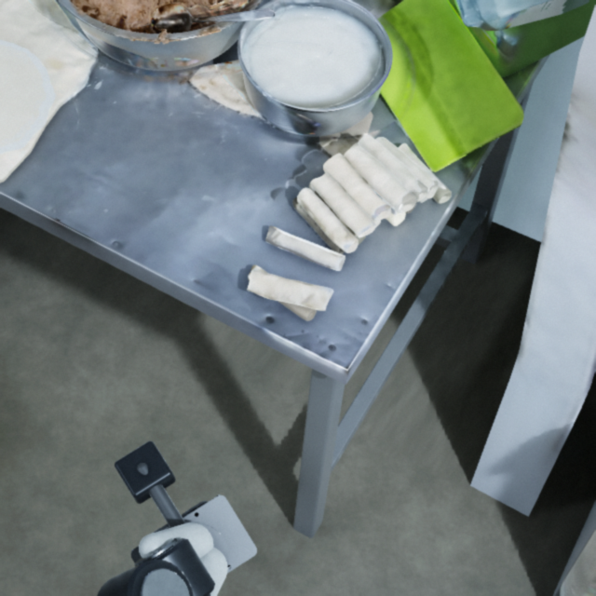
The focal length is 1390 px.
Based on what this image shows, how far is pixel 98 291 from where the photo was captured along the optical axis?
2389 mm

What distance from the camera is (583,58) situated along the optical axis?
1.363m

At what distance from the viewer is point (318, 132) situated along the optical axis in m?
1.769

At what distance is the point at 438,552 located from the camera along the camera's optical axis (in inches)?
85.63

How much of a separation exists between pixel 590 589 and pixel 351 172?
27.95 inches

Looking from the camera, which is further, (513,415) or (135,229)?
(513,415)

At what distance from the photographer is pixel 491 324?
239.1cm

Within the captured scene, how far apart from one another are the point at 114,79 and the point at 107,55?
0.042 metres

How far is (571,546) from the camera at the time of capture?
2.191m

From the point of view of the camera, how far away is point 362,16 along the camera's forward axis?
5.943 feet

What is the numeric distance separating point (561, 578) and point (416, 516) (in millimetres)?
243

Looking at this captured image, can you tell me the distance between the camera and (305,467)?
1.969m

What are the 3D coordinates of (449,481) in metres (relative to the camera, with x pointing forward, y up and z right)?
(2.237, -0.296, 0.244)

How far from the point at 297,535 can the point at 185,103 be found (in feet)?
2.431

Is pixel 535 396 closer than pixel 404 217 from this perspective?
No

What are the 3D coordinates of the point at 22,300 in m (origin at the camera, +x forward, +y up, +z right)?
(2.373, -0.004, -0.470)

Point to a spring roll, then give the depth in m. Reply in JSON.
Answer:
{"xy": [349, 181], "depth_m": 1.685}

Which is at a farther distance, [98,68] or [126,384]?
[126,384]
